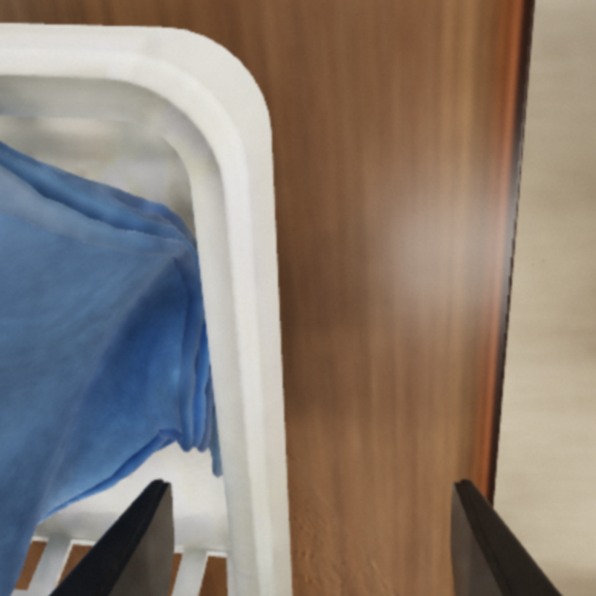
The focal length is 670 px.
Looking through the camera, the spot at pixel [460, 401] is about 13.2 cm away.
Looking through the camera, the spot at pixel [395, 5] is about 9.6 cm away.
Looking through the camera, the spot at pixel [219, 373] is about 6.6 cm away.
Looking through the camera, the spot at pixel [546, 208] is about 24.5 cm away.
